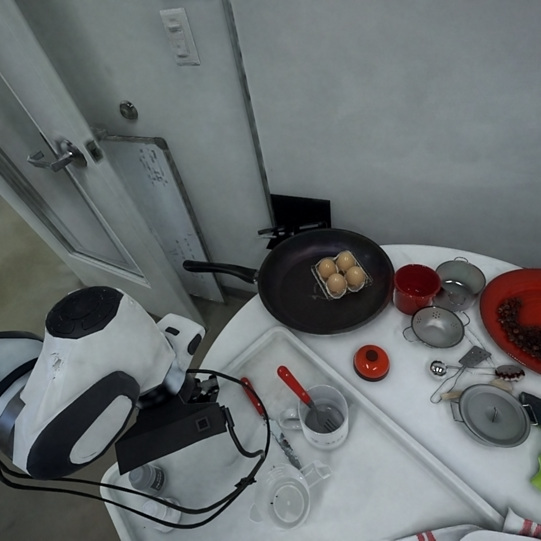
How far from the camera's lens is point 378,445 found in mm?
578

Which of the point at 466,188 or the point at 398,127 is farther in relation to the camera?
the point at 466,188

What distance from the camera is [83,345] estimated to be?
304mm

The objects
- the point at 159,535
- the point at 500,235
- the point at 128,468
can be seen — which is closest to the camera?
the point at 128,468

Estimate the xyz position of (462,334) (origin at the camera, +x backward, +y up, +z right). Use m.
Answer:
(-0.647, -0.123, 0.369)

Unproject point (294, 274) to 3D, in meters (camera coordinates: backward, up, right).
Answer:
(-0.857, -0.010, 0.060)

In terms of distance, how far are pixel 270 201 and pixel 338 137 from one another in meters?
0.33

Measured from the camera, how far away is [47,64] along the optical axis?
0.76 meters

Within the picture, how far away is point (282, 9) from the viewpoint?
2.285 feet

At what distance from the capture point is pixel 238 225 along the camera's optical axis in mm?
1298

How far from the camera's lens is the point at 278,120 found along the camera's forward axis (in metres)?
0.89

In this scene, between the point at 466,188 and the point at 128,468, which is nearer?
the point at 128,468

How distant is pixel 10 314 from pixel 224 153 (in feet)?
5.81

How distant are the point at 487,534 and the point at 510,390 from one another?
253 millimetres

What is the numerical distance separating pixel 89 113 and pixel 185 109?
407 millimetres

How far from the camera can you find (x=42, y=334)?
1834 mm

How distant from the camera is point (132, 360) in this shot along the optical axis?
348mm
